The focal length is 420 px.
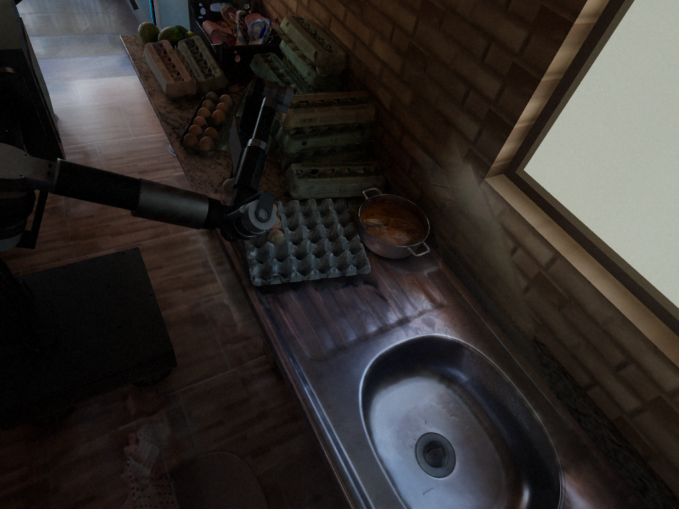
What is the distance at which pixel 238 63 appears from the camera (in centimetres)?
151.8

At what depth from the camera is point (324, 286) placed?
3.454 ft

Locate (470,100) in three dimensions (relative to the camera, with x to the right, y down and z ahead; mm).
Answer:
(303, -357, 972)

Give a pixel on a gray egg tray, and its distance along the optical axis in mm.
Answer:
(335, 244), 1105 mm

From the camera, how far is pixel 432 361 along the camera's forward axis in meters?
1.081

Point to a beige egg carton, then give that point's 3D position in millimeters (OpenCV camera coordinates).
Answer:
[347, 114], at (22, -406, 1215)

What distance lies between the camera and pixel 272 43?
1.546 meters

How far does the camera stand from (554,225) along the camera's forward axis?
93.8cm

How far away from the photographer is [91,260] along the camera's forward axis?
1.635m

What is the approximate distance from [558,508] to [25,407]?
1.471 m

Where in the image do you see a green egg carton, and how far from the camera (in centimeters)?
[212,85], 143.7 centimeters

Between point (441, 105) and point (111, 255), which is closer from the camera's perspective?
point (441, 105)

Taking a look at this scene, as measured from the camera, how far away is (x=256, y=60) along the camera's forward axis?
4.767ft

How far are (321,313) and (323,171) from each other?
1.448 ft

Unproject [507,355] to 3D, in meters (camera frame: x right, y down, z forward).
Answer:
(0.408, 0.246, 1.020)

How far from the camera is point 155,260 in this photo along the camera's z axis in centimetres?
215.8

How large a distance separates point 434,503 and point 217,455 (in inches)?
39.82

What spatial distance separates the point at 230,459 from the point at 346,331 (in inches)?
38.61

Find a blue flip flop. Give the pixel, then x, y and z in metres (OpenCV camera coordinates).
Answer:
(262,24), at (-0.300, -0.894, 1.630)

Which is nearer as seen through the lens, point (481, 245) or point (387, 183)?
point (481, 245)

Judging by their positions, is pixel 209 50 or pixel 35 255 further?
pixel 35 255
